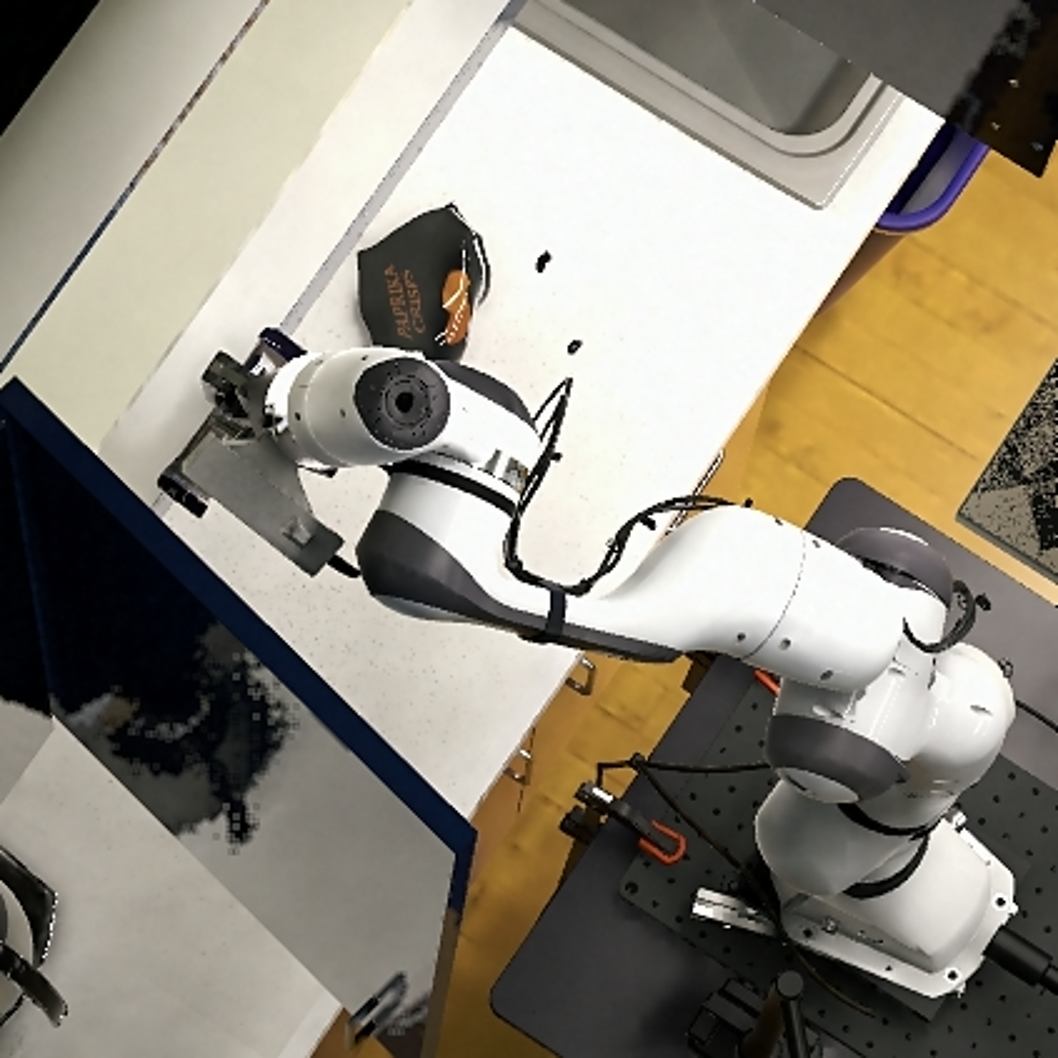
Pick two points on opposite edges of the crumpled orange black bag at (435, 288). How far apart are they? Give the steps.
True size: about 12.8 cm
Opposite edges: (362, 317), (490, 268)
Apparent size = sqrt((490 - 362)^2 + (317 - 268)^2) = 137 px
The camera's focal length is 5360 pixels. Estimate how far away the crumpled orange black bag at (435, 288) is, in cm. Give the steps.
Depth = focal length * true size / apparent size = 5360 * 12.8 / 137 = 500.8 cm
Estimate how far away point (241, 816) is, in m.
3.944
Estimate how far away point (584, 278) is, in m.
4.998
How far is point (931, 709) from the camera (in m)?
4.175
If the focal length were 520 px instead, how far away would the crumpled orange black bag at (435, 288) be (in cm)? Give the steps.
Depth = focal length * true size / apparent size = 520 * 12.8 / 137 = 48.6 cm
